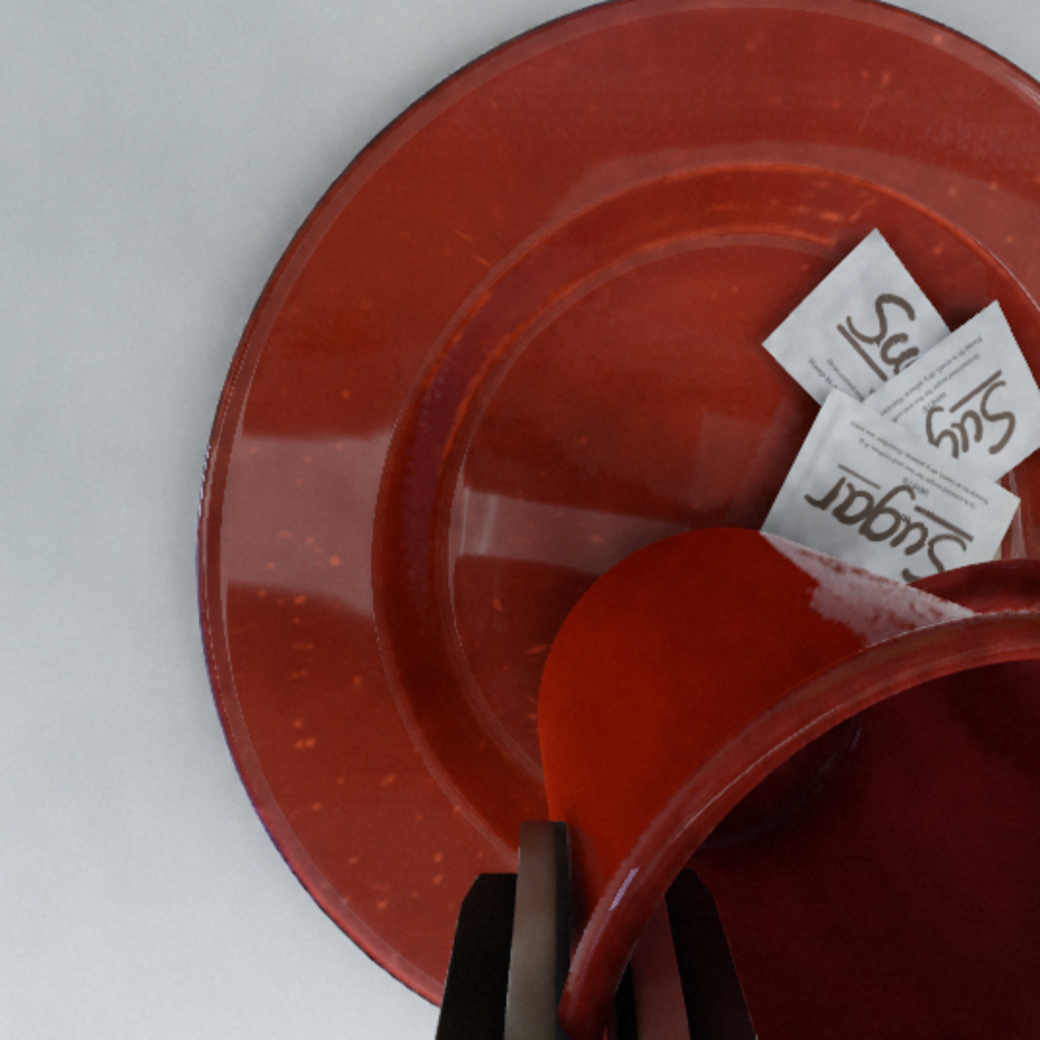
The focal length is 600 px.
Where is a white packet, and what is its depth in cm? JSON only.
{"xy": [859, 345], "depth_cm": 15.3}
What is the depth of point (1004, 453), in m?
0.161
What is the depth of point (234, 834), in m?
0.146
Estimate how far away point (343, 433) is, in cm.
12.7
